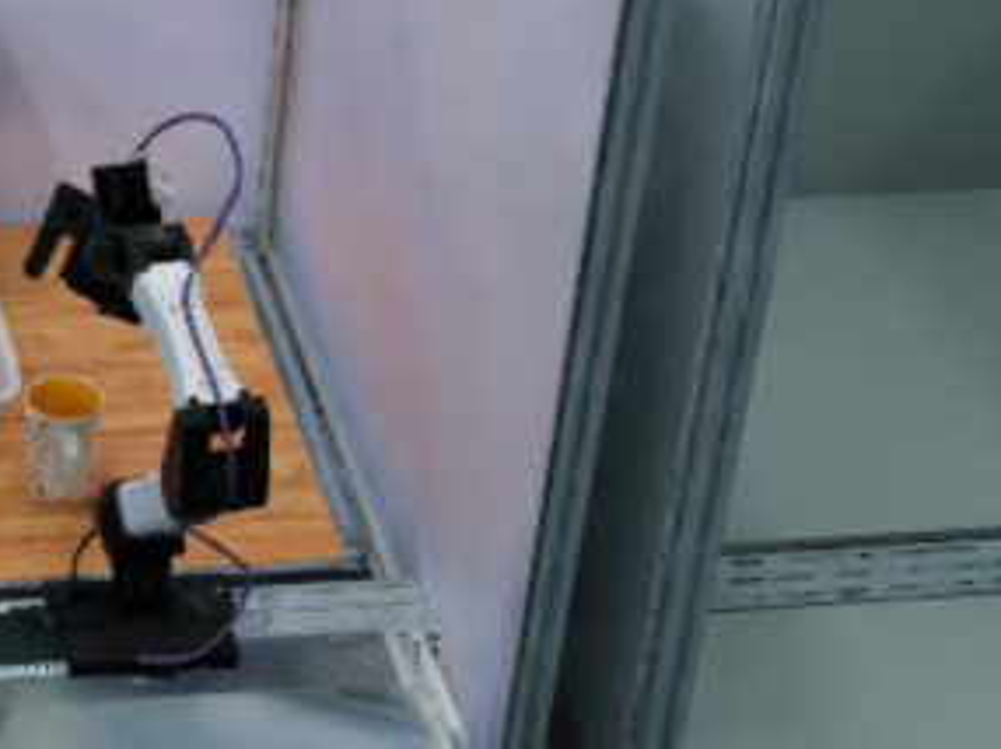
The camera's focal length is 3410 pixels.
How wide is the white mug at (71,414) where the fingers would close on it? Answer in a sentence.
Answer: For the white mug at (71,414), the width is 0.08 m.
distance camera the white mug at (71,414)
Answer in a sentence.
Answer: The distance between the lens and the white mug at (71,414) is 3.81 m.
